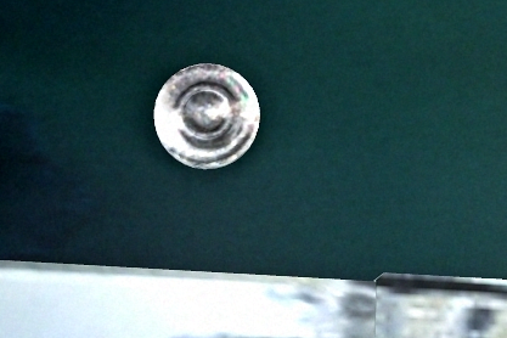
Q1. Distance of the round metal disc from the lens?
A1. 0.390 m.

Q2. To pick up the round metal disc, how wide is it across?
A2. 0.035 m.

